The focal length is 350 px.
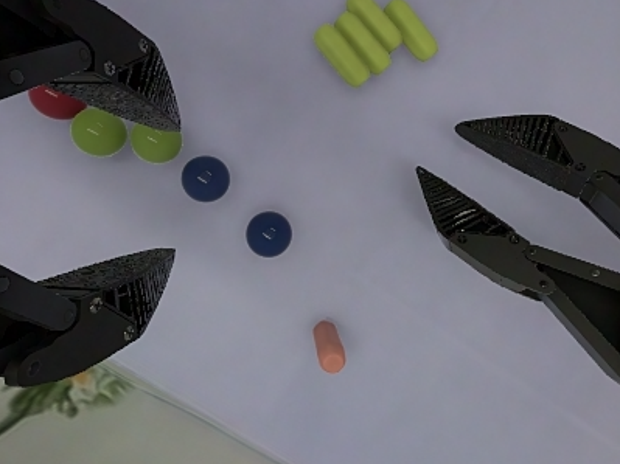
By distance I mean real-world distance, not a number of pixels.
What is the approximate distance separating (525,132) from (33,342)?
0.243 m

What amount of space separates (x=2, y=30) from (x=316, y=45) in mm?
207

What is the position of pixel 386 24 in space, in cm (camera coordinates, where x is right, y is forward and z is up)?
(5.8, 24.0, 15.9)

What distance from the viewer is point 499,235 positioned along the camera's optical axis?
18.4 centimetres

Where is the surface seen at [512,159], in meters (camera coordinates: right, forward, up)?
(0.124, 0.206, 0.048)

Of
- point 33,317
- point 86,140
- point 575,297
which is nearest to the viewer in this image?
point 33,317

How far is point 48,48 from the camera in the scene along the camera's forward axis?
88 mm

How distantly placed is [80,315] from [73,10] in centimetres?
9.1

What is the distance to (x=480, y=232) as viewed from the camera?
194 mm

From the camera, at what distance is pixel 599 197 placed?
0.582 ft

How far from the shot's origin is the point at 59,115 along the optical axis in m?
0.230

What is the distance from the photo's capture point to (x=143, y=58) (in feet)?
0.422

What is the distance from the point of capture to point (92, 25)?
101 millimetres

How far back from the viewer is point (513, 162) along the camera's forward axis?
208mm

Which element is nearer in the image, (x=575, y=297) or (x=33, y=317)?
(x=33, y=317)

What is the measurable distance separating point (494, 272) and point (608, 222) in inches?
2.72

